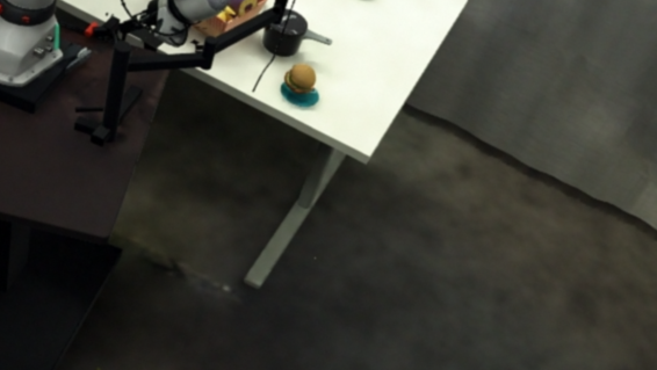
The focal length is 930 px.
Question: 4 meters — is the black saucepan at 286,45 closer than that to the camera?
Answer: Yes.

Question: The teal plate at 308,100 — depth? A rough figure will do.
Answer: 2.4 meters.

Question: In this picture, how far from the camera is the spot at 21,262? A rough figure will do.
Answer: 2.5 meters.

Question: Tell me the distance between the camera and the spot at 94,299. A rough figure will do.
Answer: 2.6 meters.

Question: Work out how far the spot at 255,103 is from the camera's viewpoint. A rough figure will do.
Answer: 2.4 meters.

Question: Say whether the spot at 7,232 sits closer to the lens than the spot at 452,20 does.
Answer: Yes.

